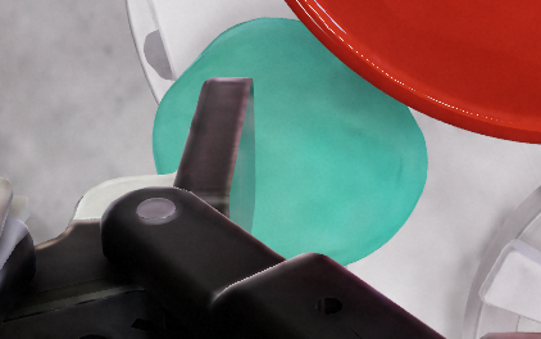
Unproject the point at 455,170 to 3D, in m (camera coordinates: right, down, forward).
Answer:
(0.055, 0.000, 0.311)

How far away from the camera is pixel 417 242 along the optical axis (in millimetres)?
317

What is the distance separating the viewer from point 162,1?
293mm

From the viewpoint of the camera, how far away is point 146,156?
0.760 meters

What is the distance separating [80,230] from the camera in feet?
0.413

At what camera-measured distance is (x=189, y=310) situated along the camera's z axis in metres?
0.105

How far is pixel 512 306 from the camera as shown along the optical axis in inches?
11.65

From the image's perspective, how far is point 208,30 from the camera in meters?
0.296

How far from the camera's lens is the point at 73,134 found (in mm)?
753

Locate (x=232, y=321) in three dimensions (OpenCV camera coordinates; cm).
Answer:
(-0.3, 1.4, 9.8)

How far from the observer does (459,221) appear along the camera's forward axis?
0.316 meters
